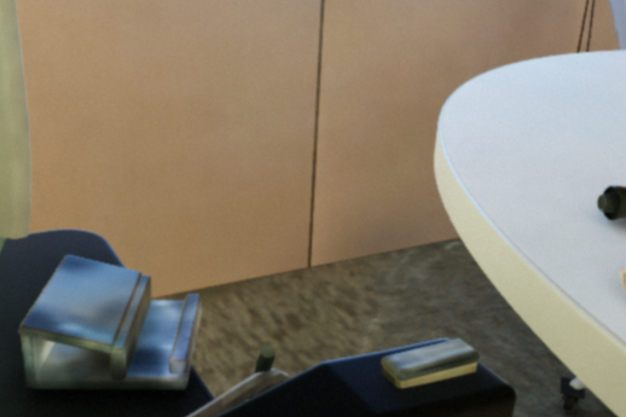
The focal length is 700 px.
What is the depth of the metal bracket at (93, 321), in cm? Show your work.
Real size ≈ 4.9 cm
Edges: (21, 321), (199, 323)
Apparent size = √((199 − 21)² + (323 − 321)²) = 178 px
Distance from the camera = focal length × real size ÷ apparent size = 700 × 4.9 ÷ 178 = 19.3 cm
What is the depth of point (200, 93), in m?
1.558
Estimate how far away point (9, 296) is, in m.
0.232
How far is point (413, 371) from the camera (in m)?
0.121
